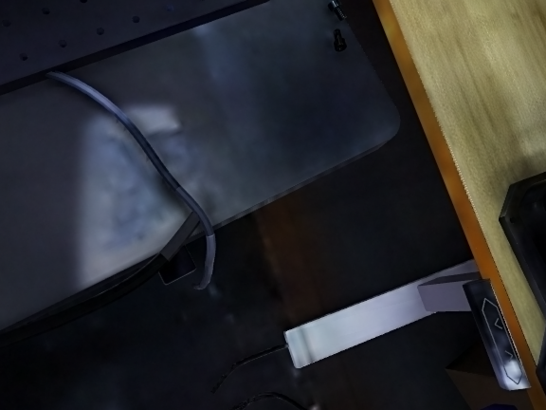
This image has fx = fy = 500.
lens-to-spot at pixel column 347, row 332 distance: 1.106 m.
d(the spot at pixel column 536, row 9, the spot at pixel column 251, row 79): 0.254 m.
sensor-to-spot at pixel column 251, row 79 distance: 0.365 m.
the spot at pixel column 210, row 270 camera distance: 0.364 m.
distance the spot at pixel column 347, row 332 to the spot at pixel column 210, row 270: 0.806 m.
the spot at pixel column 417, row 122 distance from the spot at pixel column 422, row 5: 0.941 m.
closer to camera (the spot at pixel column 417, row 122 vs the spot at pixel column 536, row 9): The spot at pixel column 536, row 9.
viewer distance to the spot at pixel column 422, row 5: 0.395 m.
